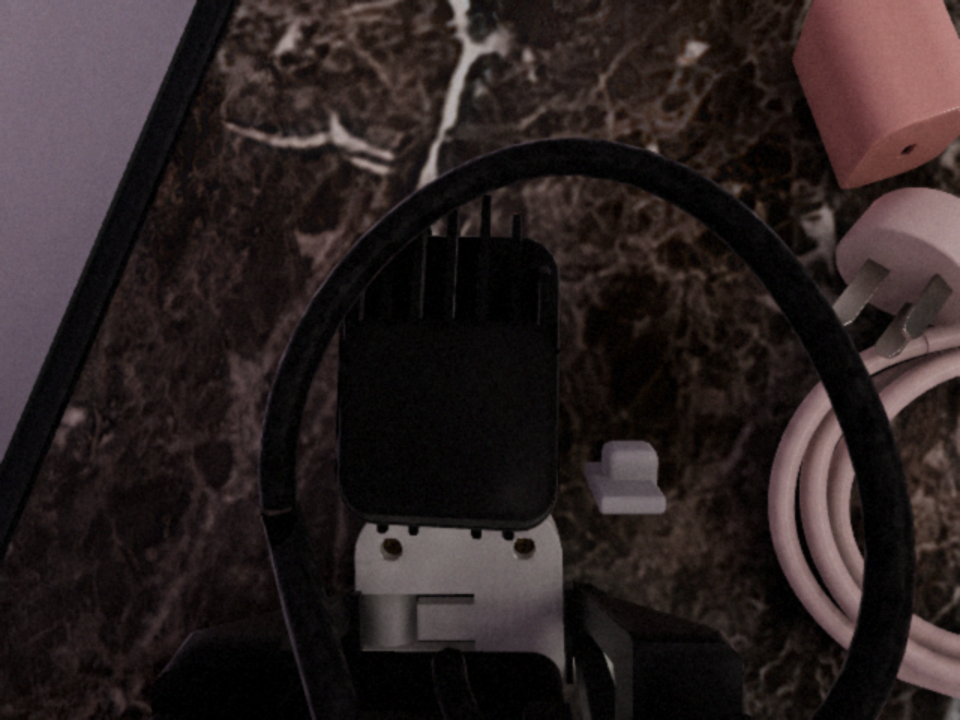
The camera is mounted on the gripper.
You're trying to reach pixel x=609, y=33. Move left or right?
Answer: right
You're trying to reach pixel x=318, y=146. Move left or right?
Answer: left
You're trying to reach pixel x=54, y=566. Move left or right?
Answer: left
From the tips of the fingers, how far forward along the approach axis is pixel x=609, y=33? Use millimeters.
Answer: 60 millimeters
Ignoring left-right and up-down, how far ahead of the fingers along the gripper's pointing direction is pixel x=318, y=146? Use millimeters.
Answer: 75 millimeters
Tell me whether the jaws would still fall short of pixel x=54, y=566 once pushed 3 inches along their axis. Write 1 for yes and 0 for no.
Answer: 0
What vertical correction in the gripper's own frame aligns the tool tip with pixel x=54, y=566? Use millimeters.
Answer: down 16 millimeters
